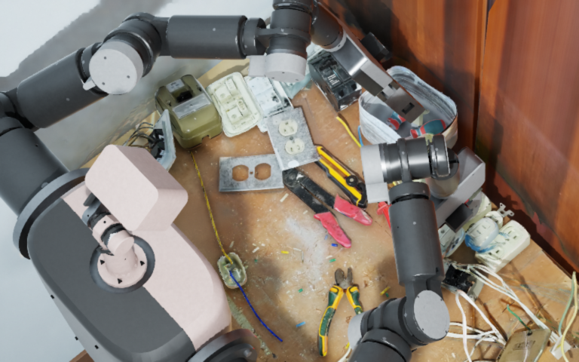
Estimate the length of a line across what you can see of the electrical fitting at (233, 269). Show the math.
Physical size: about 4.3 cm
Edges: (221, 275), (243, 265)
Size in pixels = sqrt((243 - 221)^2 + (275 - 265)^2) = 24 px
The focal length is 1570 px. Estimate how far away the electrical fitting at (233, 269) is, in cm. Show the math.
Depth = focal length * physical size / size in pixels = 1570 * 4.3 / 24 = 281.3 cm
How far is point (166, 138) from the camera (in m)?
2.80
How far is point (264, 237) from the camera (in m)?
2.75
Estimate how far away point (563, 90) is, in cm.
237.4
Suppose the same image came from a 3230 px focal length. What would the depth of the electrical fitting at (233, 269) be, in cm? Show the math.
Depth = focal length * physical size / size in pixels = 3230 * 4.3 / 24 = 578.7 cm
